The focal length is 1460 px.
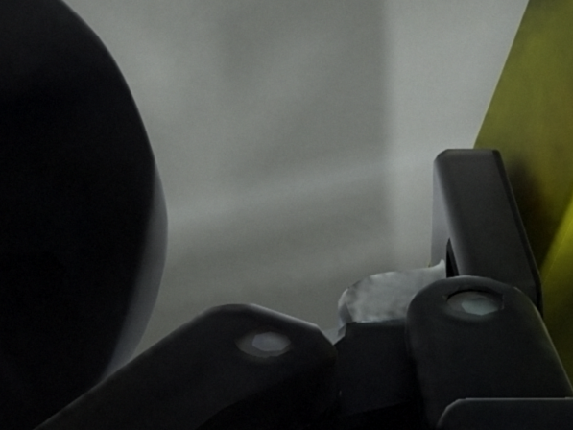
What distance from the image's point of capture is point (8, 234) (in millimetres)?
141

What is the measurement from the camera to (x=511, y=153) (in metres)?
0.170

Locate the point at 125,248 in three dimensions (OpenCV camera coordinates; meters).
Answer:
(-0.017, 0.003, 0.155)

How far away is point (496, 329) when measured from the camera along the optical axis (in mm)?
121

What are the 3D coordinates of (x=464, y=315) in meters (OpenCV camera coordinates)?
(0.015, 0.008, 0.123)

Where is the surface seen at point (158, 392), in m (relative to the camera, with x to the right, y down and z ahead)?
(-0.010, 0.014, 0.113)

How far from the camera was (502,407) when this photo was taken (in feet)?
0.336

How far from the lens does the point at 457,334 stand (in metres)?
0.120

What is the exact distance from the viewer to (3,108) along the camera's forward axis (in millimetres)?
144

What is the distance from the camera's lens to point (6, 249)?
0.141 m

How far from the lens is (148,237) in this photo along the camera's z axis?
16.0 centimetres

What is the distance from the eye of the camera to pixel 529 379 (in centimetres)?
11.3
